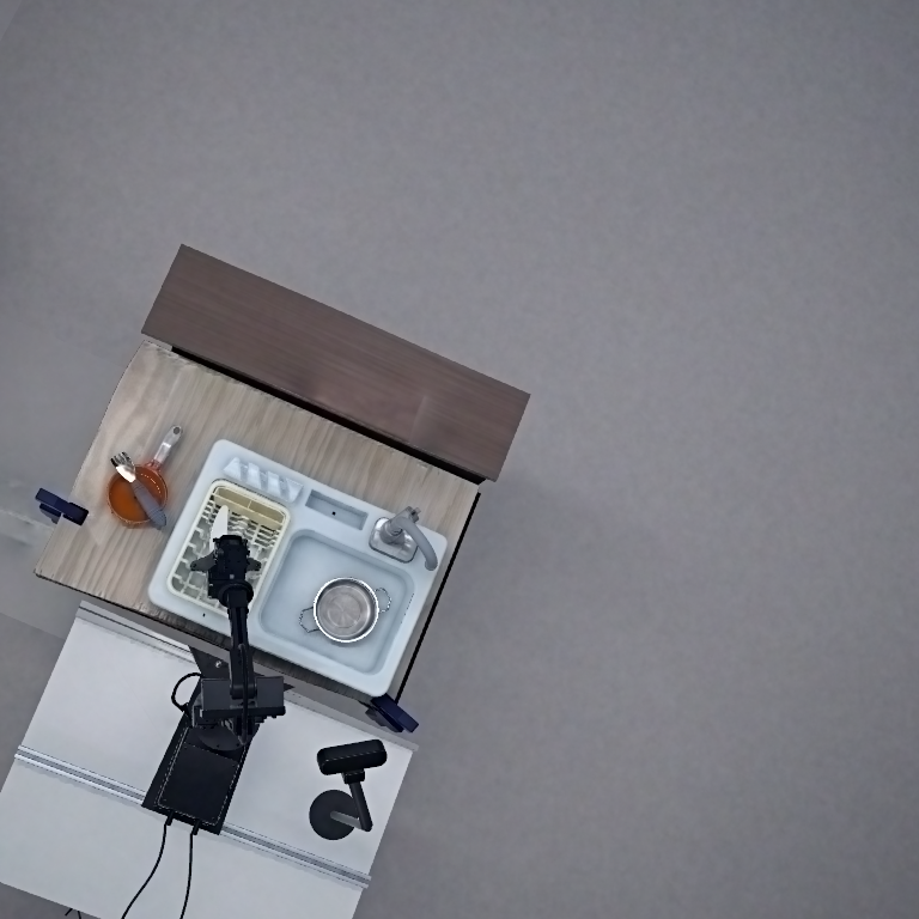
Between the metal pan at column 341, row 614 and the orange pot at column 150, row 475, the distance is 0.37 metres.
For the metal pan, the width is 0.10 metres.
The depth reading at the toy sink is 2.43 metres.
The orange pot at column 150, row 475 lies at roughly 2.42 metres from the camera.
